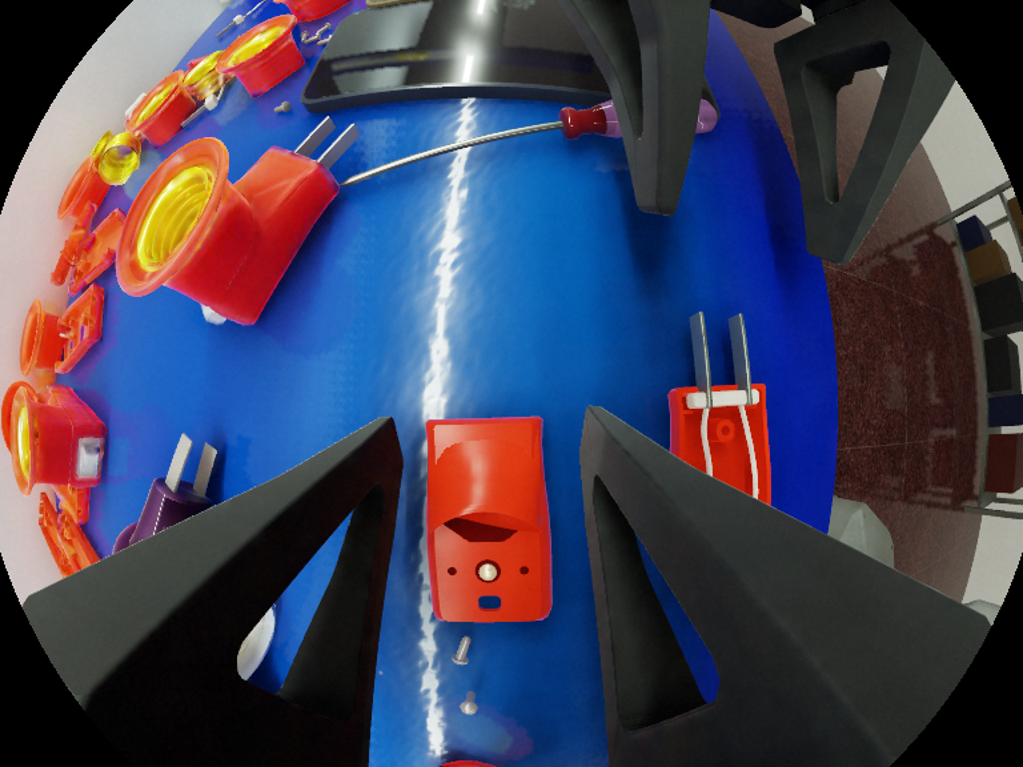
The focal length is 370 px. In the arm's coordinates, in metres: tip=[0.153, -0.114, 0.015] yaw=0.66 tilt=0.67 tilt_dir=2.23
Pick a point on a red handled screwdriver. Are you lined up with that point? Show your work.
Red handled screwdriver: pixel (586, 119)
Going straight down, the gripper lands at: (489, 434)
Error right in the picture ≈ 0.028 m
Error up in the picture ≈ 0.093 m
Picture right, in the arm's axes = (cos(yaw), sin(yaw)) = (cos(0.66), sin(0.66)) = (0.790, 0.613)
Picture up, in the arm's axes = (-sin(yaw), cos(yaw)) = (-0.613, 0.790)
Move = error right * picture right + error up * picture up = 0.028 * (0.790, 0.613) + 0.093 * (-0.613, 0.790) = (-0.035, 0.091) m
Goal = tip + move = (0.153, -0.114) + (-0.035, 0.091) = (0.118, -0.023) m
Distance to move = sqrt((-0.035)^2 + 0.091^2) = 0.097 m
Lined up (within 0.02 m)? 0.097 >= 0.02, so no
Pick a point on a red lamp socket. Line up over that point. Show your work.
Red lamp socket: pixel (209, 231)
Going straight down, the gripper lands at: (489, 434)
Error right in the picture ≈ -0.064 m
Error up in the picture ≈ 0.043 m
Picture right, in the arm's axes = (cos(yaw), sin(yaw)) = (cos(0.66), sin(0.66)) = (0.790, 0.613)
Picture up, in the arm's axes = (-sin(yaw), cos(yaw)) = (-0.613, 0.790)
Move = error right * picture right + error up * picture up = -0.064 * (0.790, 0.613) + 0.043 * (-0.613, 0.790) = (-0.077, -0.005) m
Goal = tip + move = (0.153, -0.114) + (-0.077, -0.005) = (0.076, -0.119) m
Distance to move = sqrt((-0.077)^2 + (-0.005)^2) = 0.077 m
Already lined up (within 0.02 m)? 0.077 >= 0.02, so no
